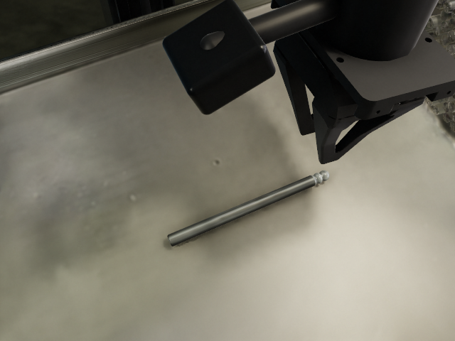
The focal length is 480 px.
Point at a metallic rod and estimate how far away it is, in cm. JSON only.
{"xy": [180, 237], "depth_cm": 36.3}
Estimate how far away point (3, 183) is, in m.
0.387
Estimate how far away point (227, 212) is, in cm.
37.3
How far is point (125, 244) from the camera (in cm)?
36.9
